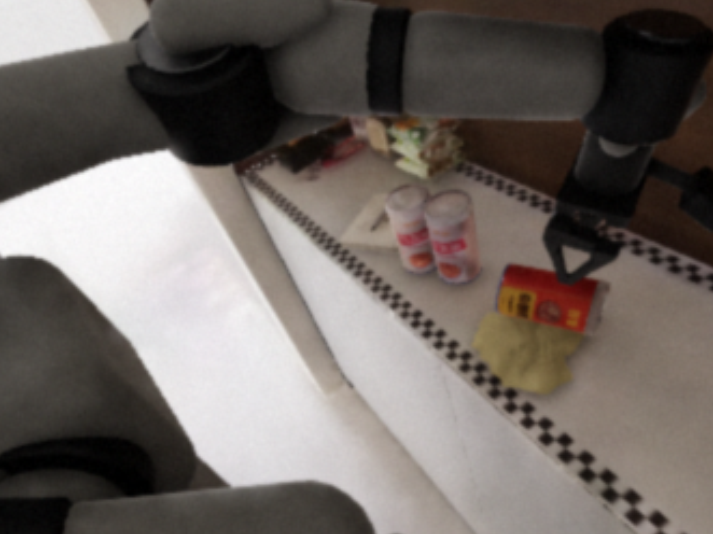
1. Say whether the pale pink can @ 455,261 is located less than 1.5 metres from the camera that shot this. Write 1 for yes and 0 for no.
1
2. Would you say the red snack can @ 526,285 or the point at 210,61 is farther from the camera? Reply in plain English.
In this photo, of the red snack can @ 526,285 and the point at 210,61, the more distant one is the red snack can @ 526,285.
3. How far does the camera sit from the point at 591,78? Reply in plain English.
The point at 591,78 sits 0.310 metres from the camera.
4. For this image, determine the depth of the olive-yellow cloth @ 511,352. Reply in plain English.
The olive-yellow cloth @ 511,352 has a depth from the camera of 0.579 metres.
